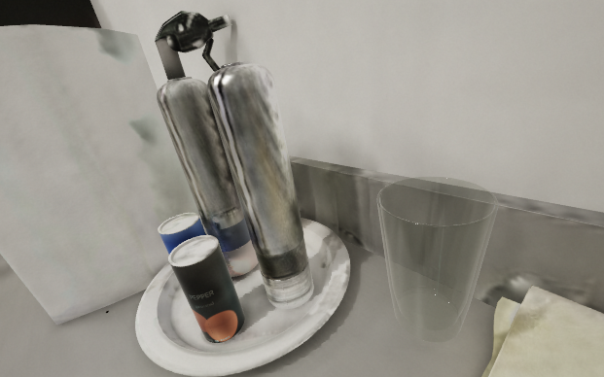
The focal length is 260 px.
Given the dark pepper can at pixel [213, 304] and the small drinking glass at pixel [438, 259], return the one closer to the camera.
The small drinking glass, by the look of it.
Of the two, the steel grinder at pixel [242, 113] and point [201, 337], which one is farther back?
Point [201, 337], it's more distant.
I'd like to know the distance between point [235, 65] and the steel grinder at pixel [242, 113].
They're about 33mm apart.
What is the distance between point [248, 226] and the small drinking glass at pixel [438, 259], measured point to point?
Straight line: 147mm.
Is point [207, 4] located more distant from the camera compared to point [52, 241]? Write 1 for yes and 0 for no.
1
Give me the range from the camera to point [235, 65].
Roughly 177mm.
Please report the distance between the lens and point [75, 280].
It's roughly 279mm from the lens.
